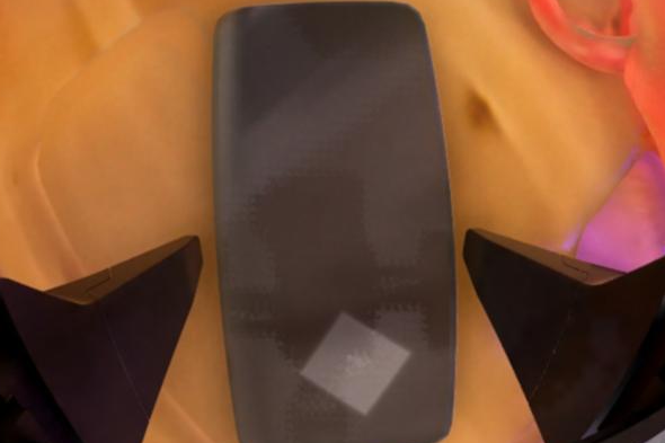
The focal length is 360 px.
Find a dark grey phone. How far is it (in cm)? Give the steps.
Position in the image: (299, 77)
Edges: (215, 237), (453, 222)
Size in the image = sqrt((453 - 215)^2 + (237 - 222)^2) = 238 px
Physical size: about 7.3 cm
Distance = focal length * physical size / size in the image = 360 * 7.3 / 238 = 11.0 cm
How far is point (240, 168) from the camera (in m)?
0.11
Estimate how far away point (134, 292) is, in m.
0.07
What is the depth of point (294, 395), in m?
0.10
